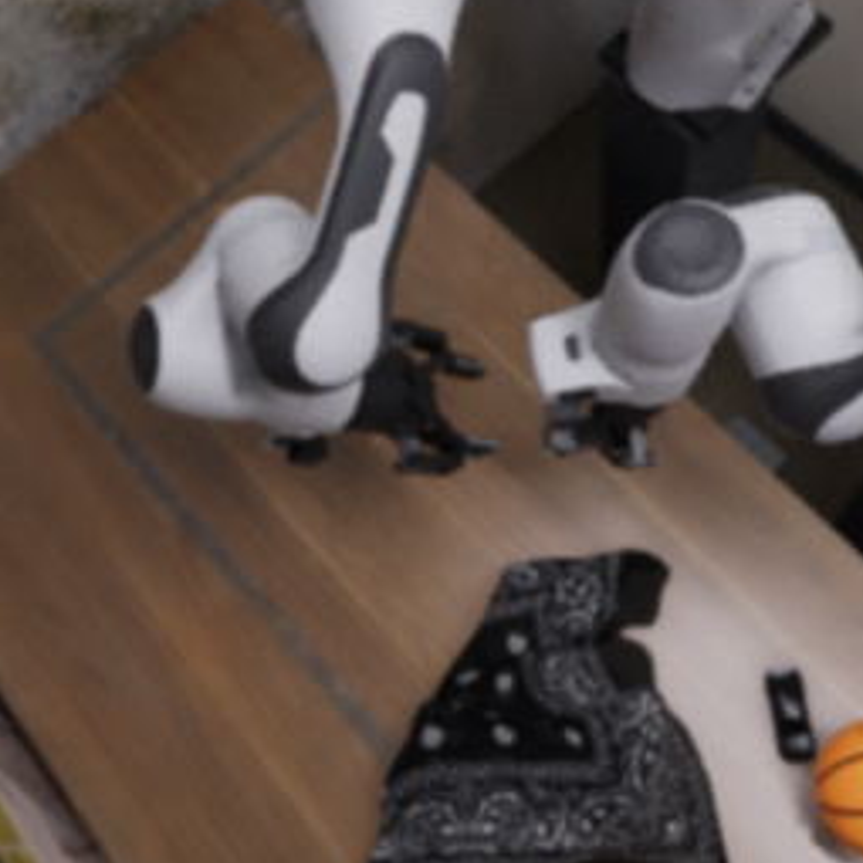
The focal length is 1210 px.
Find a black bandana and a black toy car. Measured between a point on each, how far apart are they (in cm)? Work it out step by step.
Black bandana: pixel (536, 766), depth: about 109.6 cm
Black toy car: pixel (793, 705), depth: about 110.0 cm
Gap in the image plane: about 24.1 cm
Depth gap = 110.0 - 109.6 = 0.4 cm
Total distance = sqrt(gap in the image plane^2 + depth gap^2) = sqrt(24.1^2 + 0.4^2) = 24.1 cm
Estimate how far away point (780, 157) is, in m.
2.31
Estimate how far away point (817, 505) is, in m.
2.04
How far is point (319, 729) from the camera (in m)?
1.19
